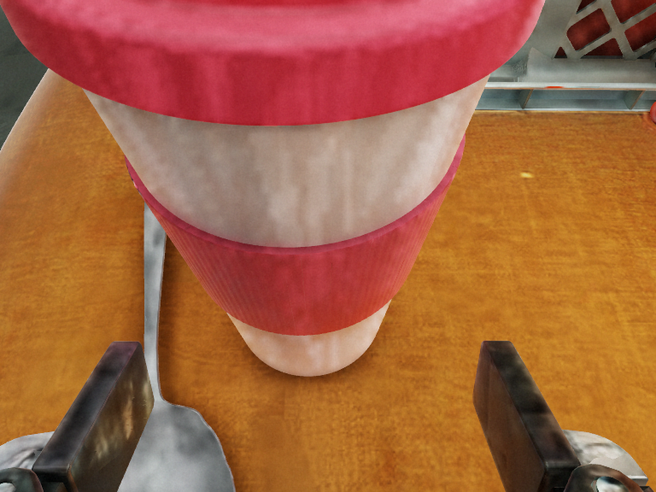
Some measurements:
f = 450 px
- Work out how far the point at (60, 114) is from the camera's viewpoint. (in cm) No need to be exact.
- About 31 centimeters
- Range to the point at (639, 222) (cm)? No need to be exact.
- About 24 centimeters
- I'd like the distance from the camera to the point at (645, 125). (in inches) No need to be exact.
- About 11 inches
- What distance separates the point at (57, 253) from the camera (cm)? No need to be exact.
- About 24 centimeters
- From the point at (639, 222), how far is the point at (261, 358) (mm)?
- About 211 millimeters
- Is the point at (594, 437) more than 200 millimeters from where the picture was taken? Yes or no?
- No
